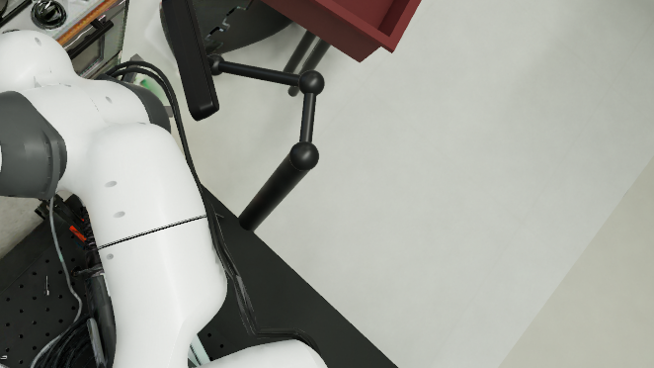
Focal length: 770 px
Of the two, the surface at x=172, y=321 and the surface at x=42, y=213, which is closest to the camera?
surface at x=172, y=321
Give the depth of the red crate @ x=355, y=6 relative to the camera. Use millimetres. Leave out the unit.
1761
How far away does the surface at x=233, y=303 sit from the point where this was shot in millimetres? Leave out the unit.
1206
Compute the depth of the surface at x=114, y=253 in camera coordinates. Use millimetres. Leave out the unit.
715
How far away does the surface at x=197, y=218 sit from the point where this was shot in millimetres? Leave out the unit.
744
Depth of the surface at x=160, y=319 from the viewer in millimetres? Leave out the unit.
704
